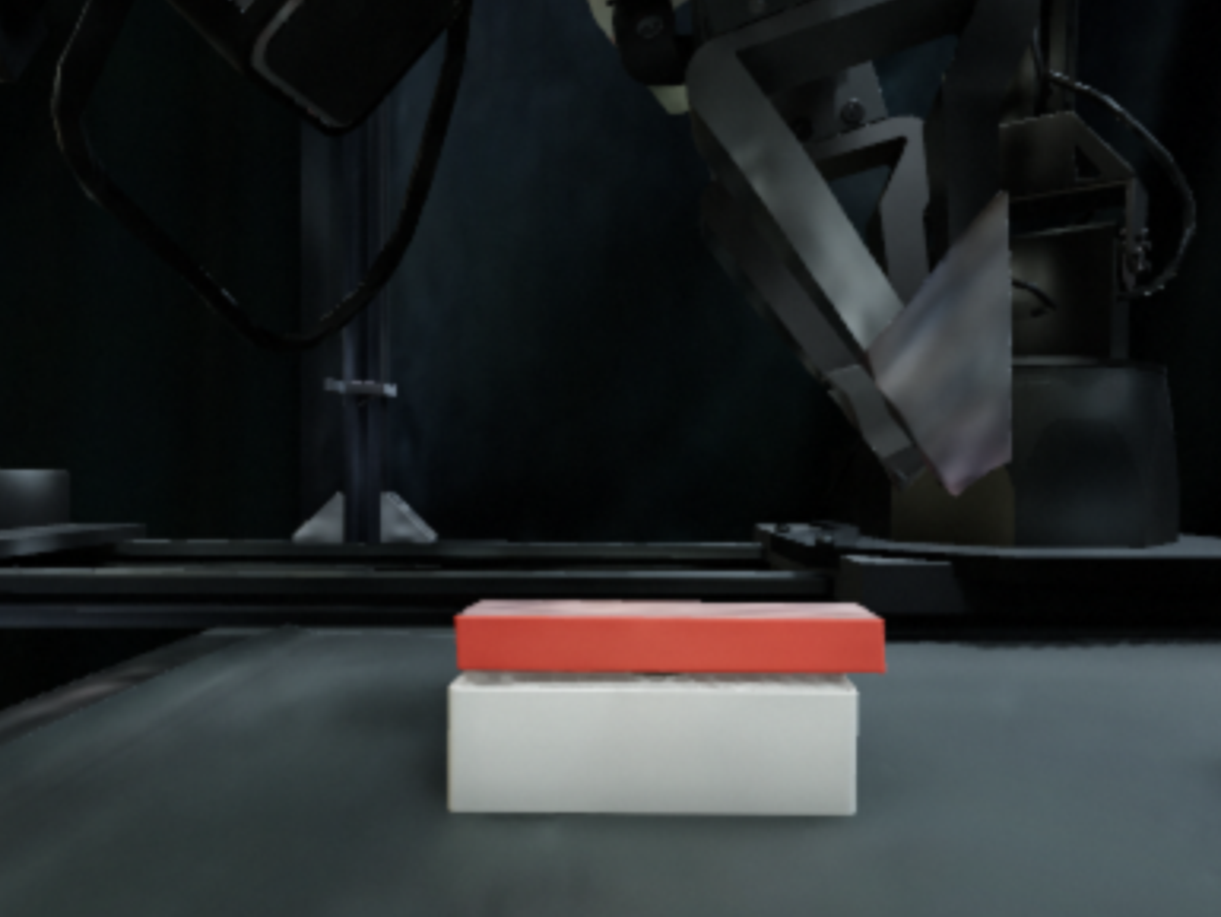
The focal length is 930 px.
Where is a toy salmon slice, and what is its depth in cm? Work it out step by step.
Location: (524, 648)
Opposite edges: (456, 636), (884, 636)
Size in the image = 884 - 456 = 428 px
True size ≈ 7.4 cm
Depth = focal length * true size / size in the image = 930 * 7.4 / 428 = 16.1 cm
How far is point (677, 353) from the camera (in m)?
0.56
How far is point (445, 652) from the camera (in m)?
0.30
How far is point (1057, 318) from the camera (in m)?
0.39
